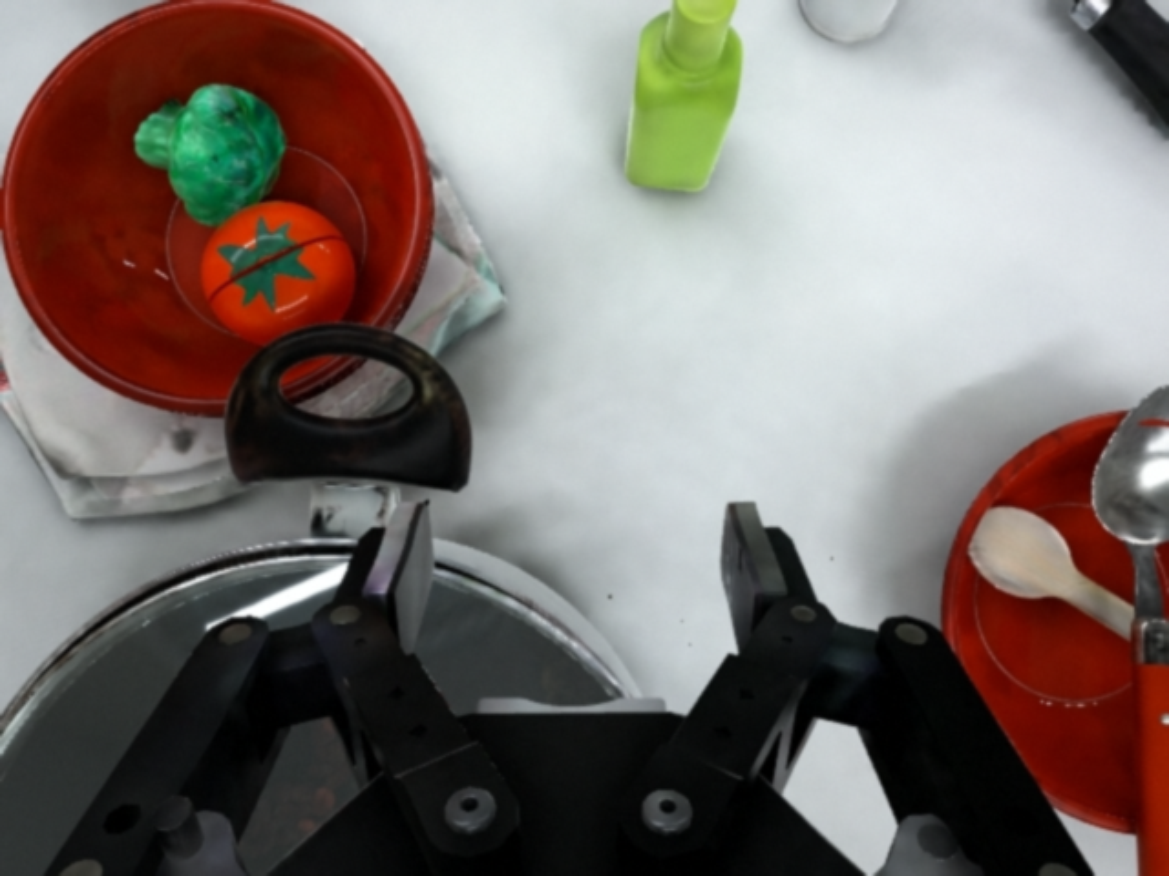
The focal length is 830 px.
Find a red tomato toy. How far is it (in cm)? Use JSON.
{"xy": [284, 229], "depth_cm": 32.1}
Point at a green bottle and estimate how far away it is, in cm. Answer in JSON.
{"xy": [673, 154], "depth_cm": 34.5}
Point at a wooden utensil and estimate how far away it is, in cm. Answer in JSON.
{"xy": [1005, 533], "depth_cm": 34.8}
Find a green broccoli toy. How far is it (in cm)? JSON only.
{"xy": [262, 114], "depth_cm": 33.3}
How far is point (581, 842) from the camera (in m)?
0.112
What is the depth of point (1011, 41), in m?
0.391
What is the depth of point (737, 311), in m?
0.381
